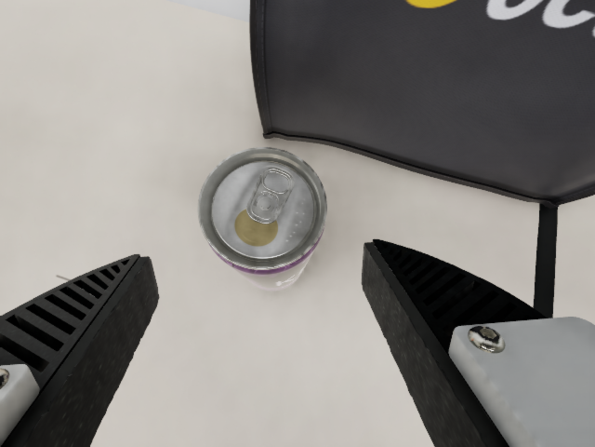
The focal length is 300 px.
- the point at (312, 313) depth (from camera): 0.264 meters
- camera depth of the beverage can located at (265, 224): 0.130 meters
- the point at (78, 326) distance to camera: 0.084 meters
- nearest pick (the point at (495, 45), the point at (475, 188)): the point at (495, 45)
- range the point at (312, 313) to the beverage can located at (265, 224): 0.158 meters
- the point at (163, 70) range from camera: 0.323 meters
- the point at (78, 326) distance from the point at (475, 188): 0.332 meters
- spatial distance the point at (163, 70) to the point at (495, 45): 0.306 meters
